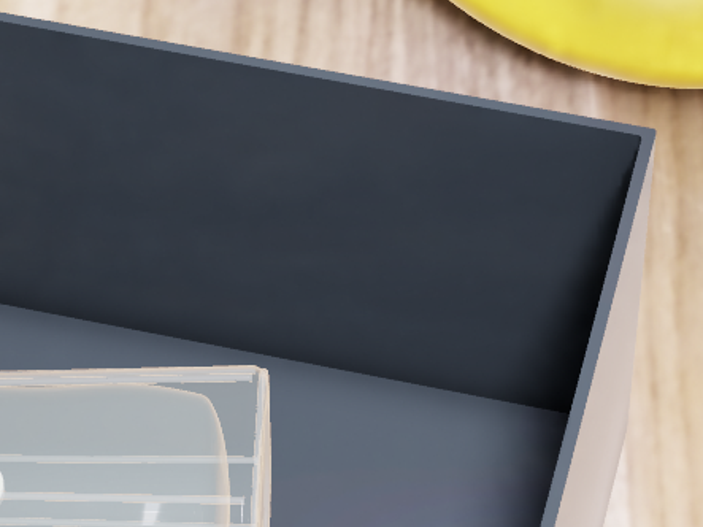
What depth would a depth sensor at the camera report for the spot at pixel 140,238 in cm? Number only. 57.2
Camera distance of the spot at pixel 349,235 in cm? Number only. 55.7
So how far is the spot at pixel 543,5 from the spot at pixel 121,324 in cm? Number only. 10.2
distance camera the spot at pixel 543,5
In cm, please. Number only. 61.8
Is the spot at pixel 619,2 more in the foreground than the spot at pixel 537,148? No.
Need depth of the spot at pixel 121,324 from the camera. In cm, please. Number only. 59.2
What is the true 3D distance from the spot at pixel 349,235 to the spot at pixel 619,2 in cm? Number only. 8.8
